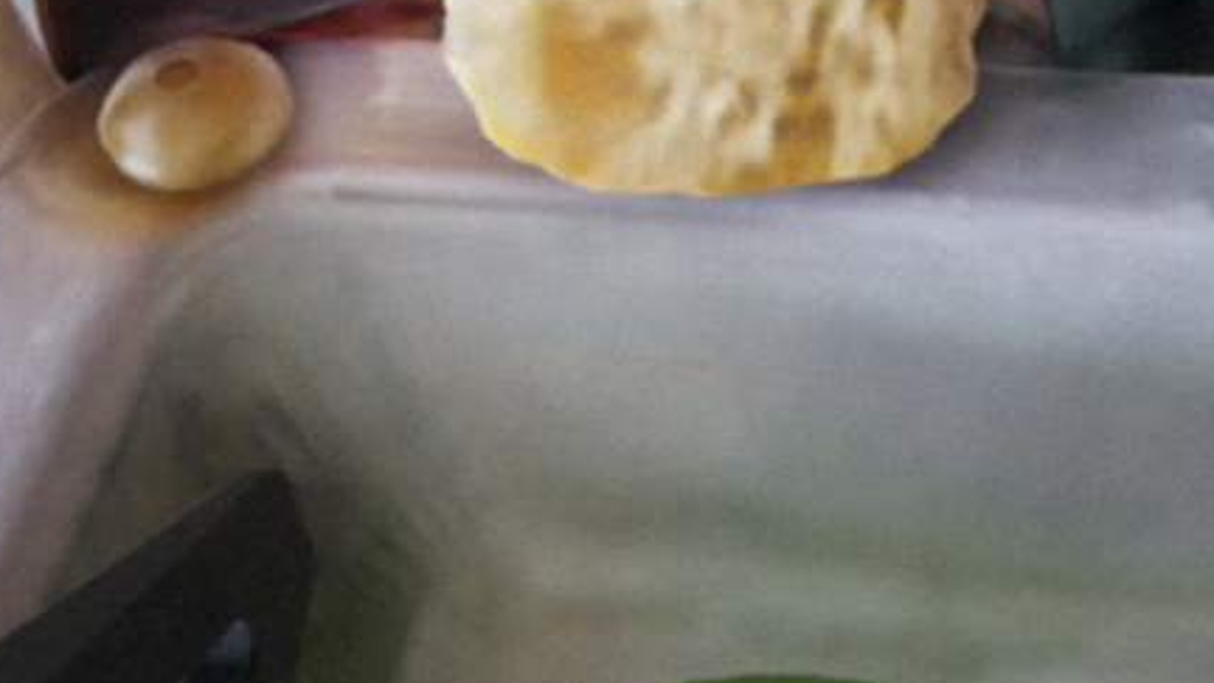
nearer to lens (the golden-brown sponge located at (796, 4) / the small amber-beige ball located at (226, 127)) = golden-brown sponge
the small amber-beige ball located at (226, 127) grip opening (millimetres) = 33
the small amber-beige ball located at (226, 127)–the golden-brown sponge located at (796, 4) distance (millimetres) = 107
